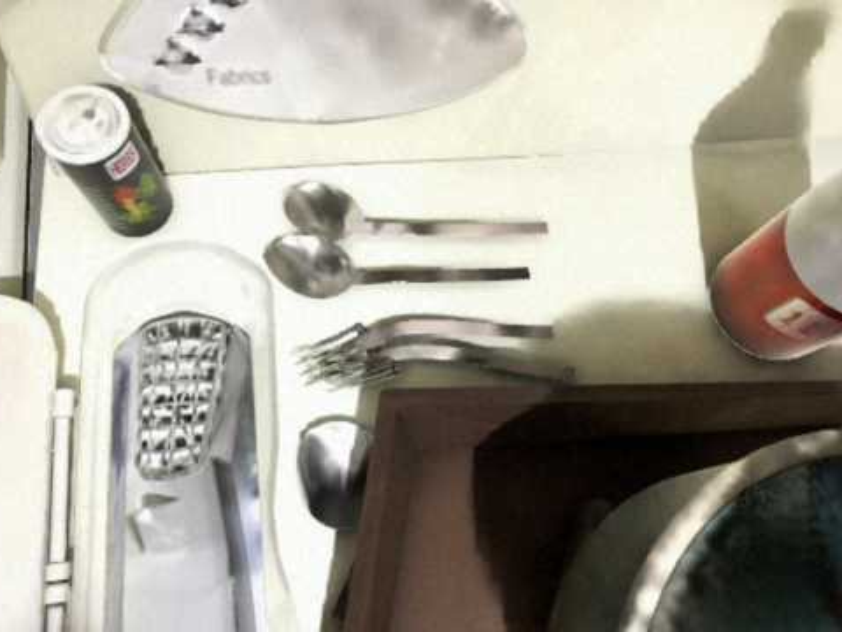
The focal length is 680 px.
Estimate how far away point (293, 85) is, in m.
0.390
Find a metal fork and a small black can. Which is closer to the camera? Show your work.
Metal fork: at (523, 332), depth ≈ 40.1 cm
Small black can: at (113, 188), depth ≈ 35.5 cm
Comparison: 35.5 < 40.1
Answer: small black can
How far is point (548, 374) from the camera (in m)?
0.391
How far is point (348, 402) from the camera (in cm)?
38.4
